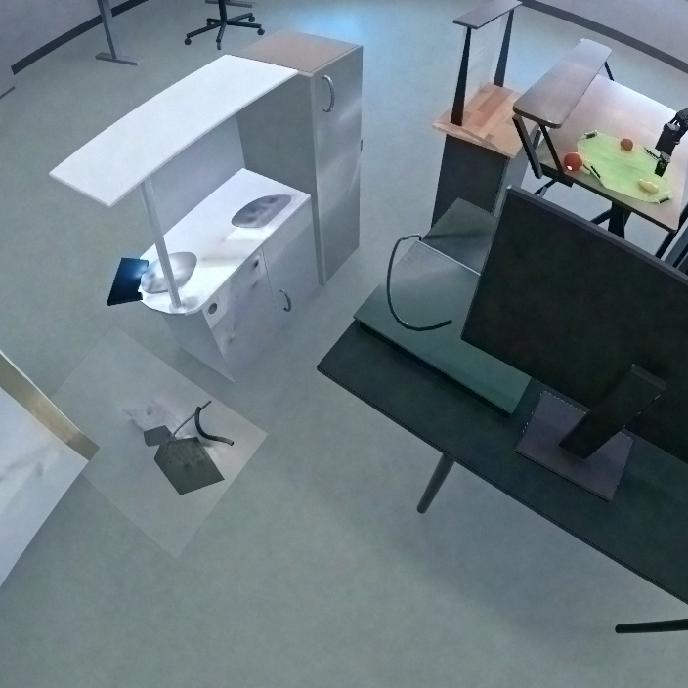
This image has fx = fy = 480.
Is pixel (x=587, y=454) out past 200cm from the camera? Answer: no
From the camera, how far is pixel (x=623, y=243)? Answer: 47.5cm
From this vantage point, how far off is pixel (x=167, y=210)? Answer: 134.7cm
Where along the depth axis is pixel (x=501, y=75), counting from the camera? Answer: 155.7cm
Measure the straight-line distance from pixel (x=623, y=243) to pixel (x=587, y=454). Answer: 45.2cm
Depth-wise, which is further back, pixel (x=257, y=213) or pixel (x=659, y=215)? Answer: pixel (x=257, y=213)
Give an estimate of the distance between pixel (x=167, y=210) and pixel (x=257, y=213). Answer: 27.3cm
